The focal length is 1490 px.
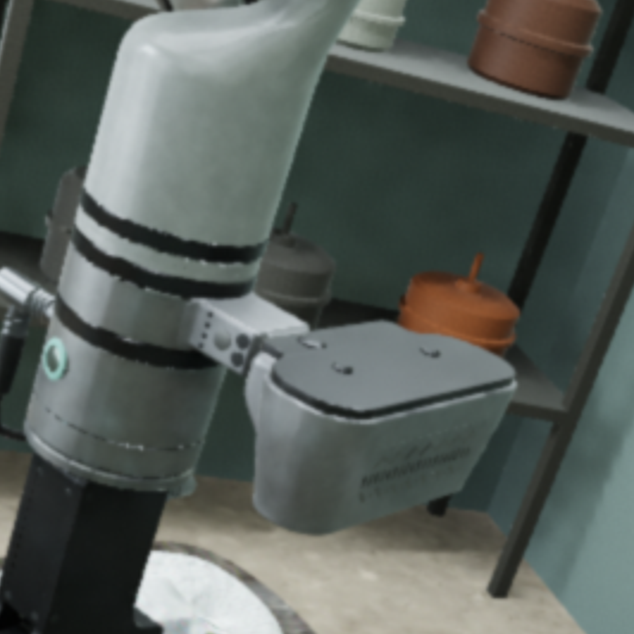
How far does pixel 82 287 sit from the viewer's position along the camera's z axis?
43.5 cm

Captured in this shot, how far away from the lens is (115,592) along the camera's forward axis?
489 mm

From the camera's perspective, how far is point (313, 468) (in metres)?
0.38

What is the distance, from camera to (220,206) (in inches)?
16.58

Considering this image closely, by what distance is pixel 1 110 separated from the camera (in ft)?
7.22

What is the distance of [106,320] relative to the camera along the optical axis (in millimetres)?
431

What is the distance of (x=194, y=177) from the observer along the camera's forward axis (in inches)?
16.36

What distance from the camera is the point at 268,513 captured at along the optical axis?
0.39 meters

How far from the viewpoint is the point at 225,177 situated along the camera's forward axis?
41.8 cm
